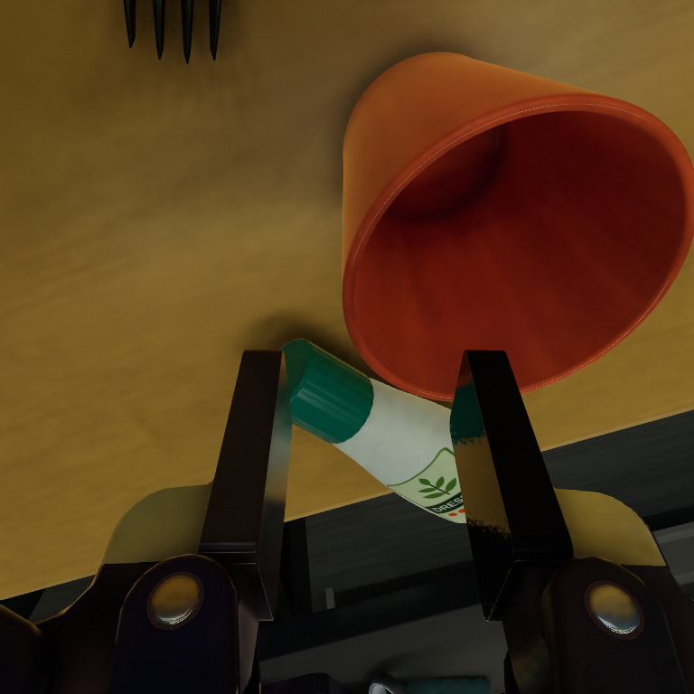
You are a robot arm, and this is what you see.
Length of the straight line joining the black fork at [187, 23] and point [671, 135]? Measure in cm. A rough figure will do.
It comes to 12 centimetres.
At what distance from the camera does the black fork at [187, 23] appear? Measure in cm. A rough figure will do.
The depth is 13 centimetres.
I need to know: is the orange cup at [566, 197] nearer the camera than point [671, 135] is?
no
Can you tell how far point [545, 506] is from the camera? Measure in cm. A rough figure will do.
Approximately 6 centimetres.
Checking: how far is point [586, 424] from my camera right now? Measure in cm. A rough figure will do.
That's 30 centimetres.
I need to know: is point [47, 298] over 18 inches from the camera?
no
